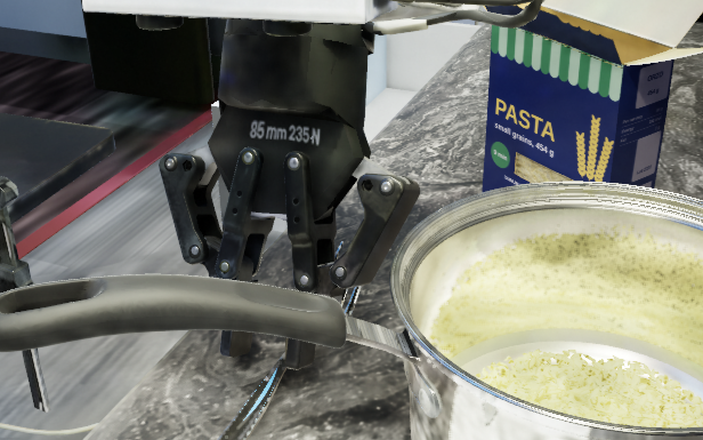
| more remote of the spot at (686,72) and the silver saucepan at (636,306) | The spot at (686,72) |
| the spot at (21,384) distance from lens | 1845 millimeters |
| the spot at (394,366)/the spot at (562,1) farther from lens | The spot at (562,1) |
